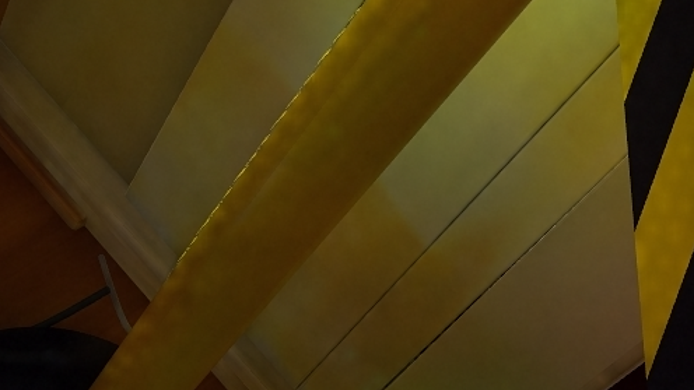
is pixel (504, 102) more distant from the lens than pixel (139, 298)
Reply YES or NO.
NO.
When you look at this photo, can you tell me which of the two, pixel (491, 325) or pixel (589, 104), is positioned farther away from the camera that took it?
Farther: pixel (491, 325)
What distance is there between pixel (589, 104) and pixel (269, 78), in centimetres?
About 31.4 cm apart.
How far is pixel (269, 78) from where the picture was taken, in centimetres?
That's 119.9 cm.
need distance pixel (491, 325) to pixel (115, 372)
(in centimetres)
approx 30.7 cm
